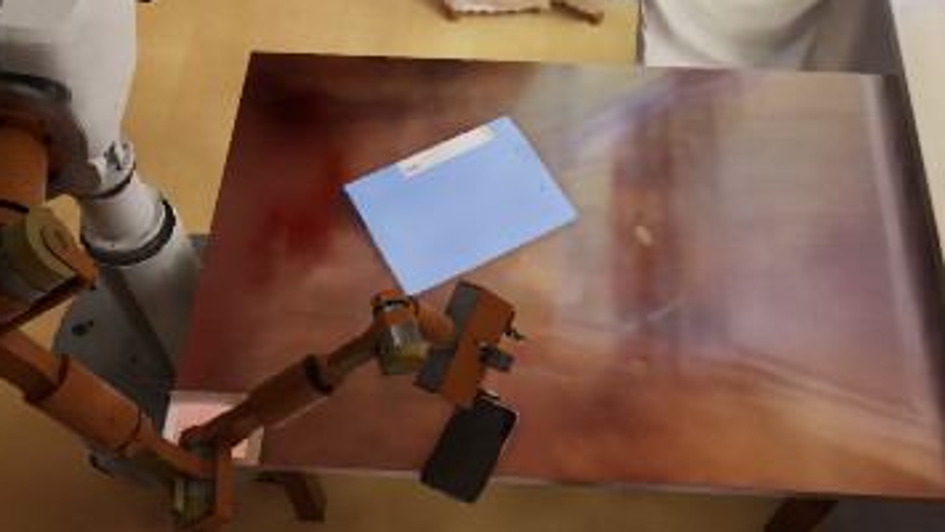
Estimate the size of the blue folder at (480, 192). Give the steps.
Actual size ≈ 31.3 cm
Edge pixels: (375, 242), (542, 164)
Size in the image = √((542 - 375)² + (242 - 164)²) = 184 px
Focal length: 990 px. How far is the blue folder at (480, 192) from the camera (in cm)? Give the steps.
Depth = focal length × actual size / size in the image = 990 × 31.3 / 184 = 168.4 cm
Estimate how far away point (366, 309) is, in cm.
156.0
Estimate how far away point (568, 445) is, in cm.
143.9
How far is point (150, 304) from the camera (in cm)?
171.4
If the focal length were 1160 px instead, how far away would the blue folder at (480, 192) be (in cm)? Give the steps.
Depth = focal length × actual size / size in the image = 1160 × 31.3 / 184 = 197.3 cm
